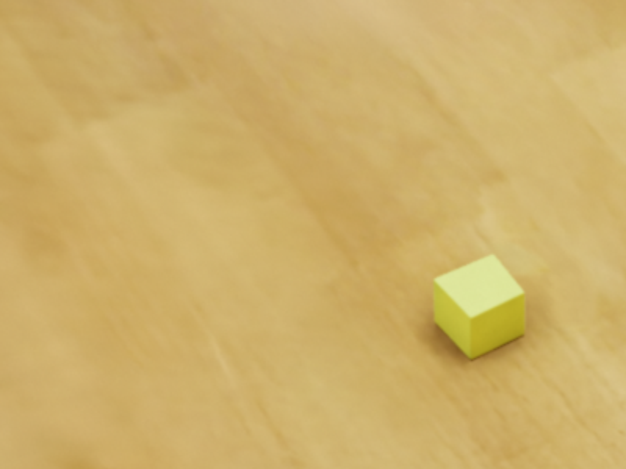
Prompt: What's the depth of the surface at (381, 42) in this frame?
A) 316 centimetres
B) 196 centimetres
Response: B

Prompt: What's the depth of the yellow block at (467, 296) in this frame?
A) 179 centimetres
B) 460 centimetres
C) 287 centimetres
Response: A

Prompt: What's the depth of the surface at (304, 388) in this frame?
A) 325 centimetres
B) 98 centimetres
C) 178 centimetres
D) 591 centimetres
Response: C

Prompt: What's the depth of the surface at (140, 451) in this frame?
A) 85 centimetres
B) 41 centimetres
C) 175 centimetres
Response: C

